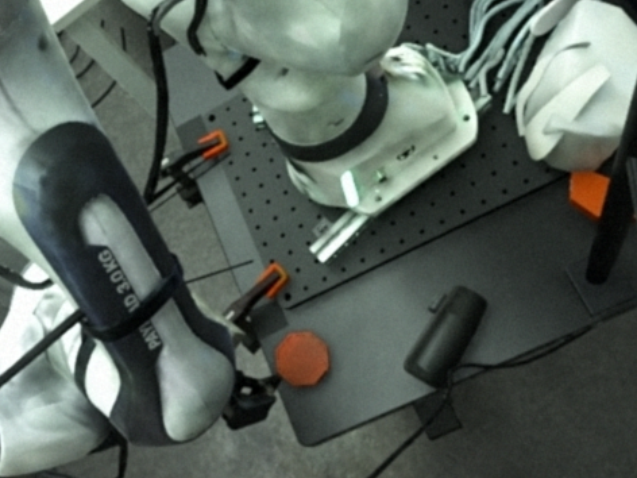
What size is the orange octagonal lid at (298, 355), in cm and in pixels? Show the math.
Actual span ≈ 6.5 cm
Opposite edges: (282, 342), (323, 376)
Apparent span = √((323 − 282)² + (376 − 342)²) = 53 px
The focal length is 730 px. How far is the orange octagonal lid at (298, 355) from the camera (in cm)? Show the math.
Distance from the camera = focal length × actual span ÷ apparent span = 730 × 6.5 ÷ 53 = 89.5 cm
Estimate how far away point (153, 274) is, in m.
0.413
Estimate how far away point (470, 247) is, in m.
0.844
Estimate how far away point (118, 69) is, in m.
1.477
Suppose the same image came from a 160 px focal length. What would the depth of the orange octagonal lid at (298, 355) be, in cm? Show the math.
Distance from the camera = focal length × actual span ÷ apparent span = 160 × 6.5 ÷ 53 = 19.6 cm
